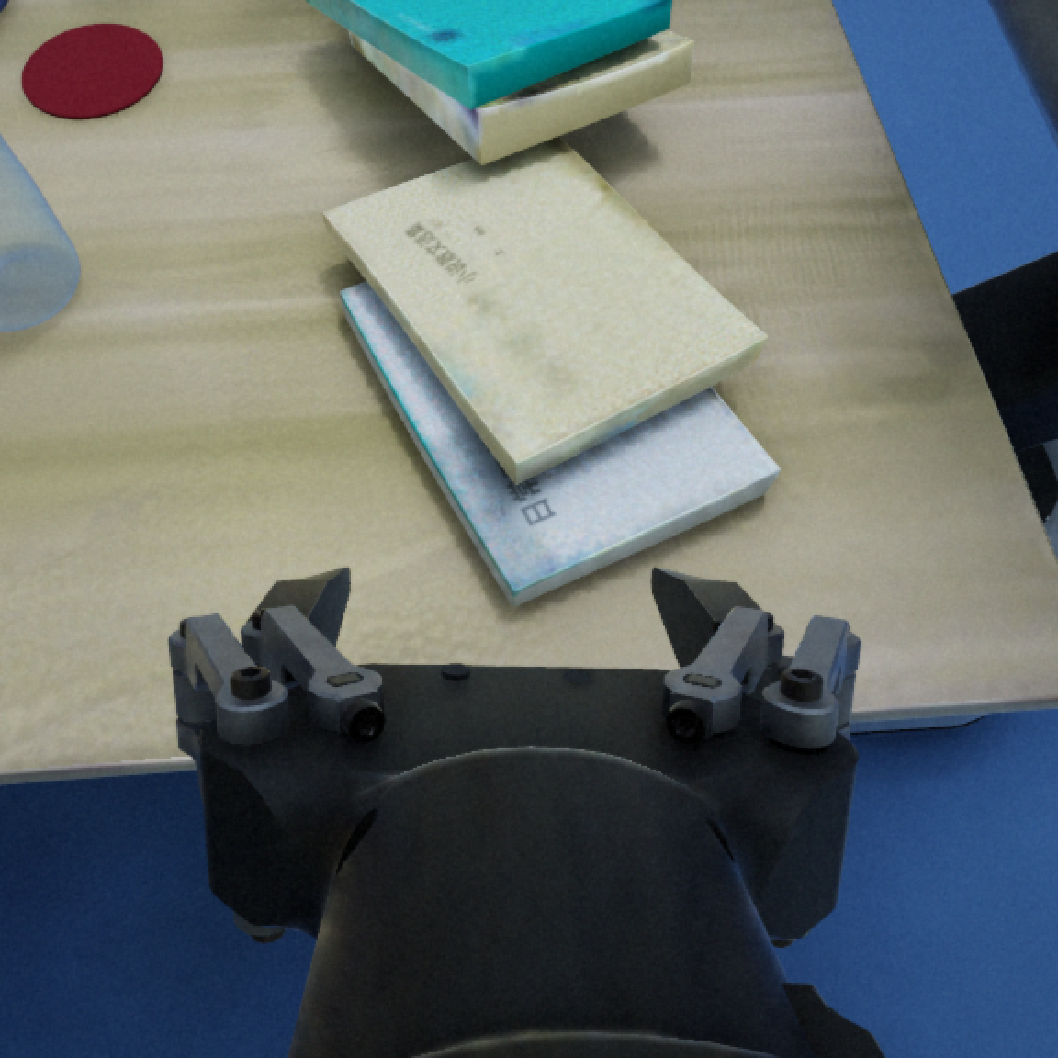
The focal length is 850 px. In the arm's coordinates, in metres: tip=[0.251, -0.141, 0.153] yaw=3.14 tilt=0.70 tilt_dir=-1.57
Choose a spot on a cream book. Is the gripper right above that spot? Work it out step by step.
Cream book: at (500, 256)
Spot straight below the gripper: (490, 707)
Gap right in the picture ≈ 0.006 m
Gap up in the picture ≈ 0.225 m
Picture right, in the arm's axes = (cos(yaw), sin(yaw)) = (cos(3.14), sin(3.14)) = (-1.000, 0.002)
Picture up, in the arm's axes = (-sin(yaw), cos(yaw)) = (-0.002, -1.000)
Move = gap right × picture right + gap up × picture up = 0.006 × (-1.000, 0.002) + 0.225 × (-0.002, -1.000) = (-0.006, -0.225) m
Goal = tip + move = (0.251, -0.141) + (-0.006, -0.225) = (0.245, -0.366) m
Distance to move = √((-0.006)² + (-0.225)²) = 0.225 m
Lined up (within 0.02 m)? 0.225 ≥ 0.02, so no
